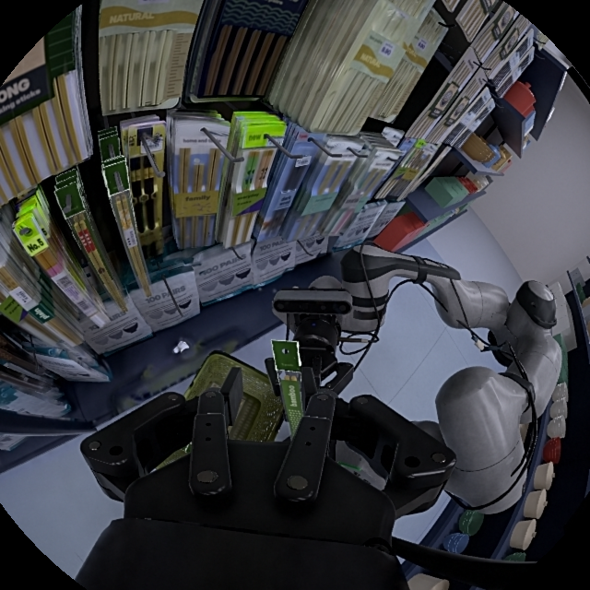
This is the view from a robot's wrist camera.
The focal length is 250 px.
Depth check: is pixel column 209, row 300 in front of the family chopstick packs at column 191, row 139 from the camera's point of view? no
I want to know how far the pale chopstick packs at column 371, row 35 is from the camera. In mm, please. 173 mm
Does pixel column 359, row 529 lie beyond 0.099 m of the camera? no
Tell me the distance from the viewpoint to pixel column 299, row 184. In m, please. 0.439 m
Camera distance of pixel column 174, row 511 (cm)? 4.4 cm
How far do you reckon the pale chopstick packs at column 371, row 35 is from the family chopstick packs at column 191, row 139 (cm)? 27.4 cm
